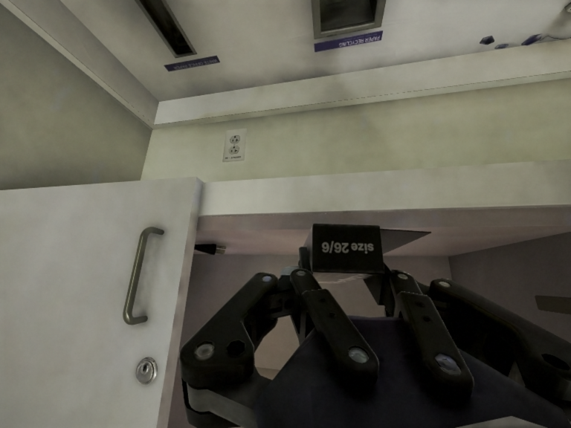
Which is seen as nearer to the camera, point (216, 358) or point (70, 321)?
point (216, 358)

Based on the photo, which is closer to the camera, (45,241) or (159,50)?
(45,241)

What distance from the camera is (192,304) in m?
0.572

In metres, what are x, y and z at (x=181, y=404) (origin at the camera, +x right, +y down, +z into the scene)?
(-0.163, 0.300, 0.346)

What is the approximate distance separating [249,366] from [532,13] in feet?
2.925

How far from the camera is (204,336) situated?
76 millimetres

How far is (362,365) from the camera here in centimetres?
6.1

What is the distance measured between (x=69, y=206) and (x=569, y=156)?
99.4 centimetres

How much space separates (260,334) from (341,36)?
711mm

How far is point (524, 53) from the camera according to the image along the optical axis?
571 millimetres

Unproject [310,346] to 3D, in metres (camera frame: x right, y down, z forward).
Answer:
(0.009, 0.046, 0.076)

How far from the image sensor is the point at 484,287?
1.211ft

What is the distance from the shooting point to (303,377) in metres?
0.066

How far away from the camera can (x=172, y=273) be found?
0.263 metres

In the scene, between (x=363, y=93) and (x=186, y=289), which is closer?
(x=186, y=289)

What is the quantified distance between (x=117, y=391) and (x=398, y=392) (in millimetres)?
310

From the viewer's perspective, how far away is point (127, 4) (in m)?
0.517

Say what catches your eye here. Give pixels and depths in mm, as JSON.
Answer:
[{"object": "black box", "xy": [343, 247], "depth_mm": 129}]
